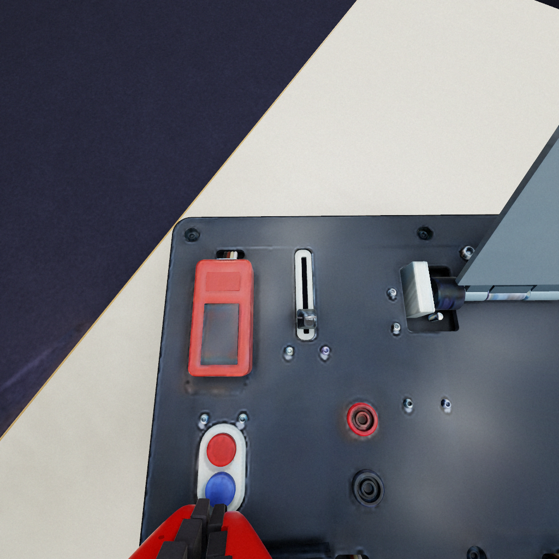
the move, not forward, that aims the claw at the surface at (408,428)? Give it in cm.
Right by 6.0 cm, then up by 1.5 cm
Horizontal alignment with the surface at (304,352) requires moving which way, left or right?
Right
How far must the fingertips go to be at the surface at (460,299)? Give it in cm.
About 11.5 cm
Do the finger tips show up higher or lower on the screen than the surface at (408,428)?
Lower
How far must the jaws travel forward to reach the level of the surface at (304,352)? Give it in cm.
About 3.1 cm
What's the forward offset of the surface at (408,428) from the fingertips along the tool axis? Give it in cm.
About 2.1 cm
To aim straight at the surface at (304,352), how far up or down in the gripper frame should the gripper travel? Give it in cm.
Up by 4.5 cm
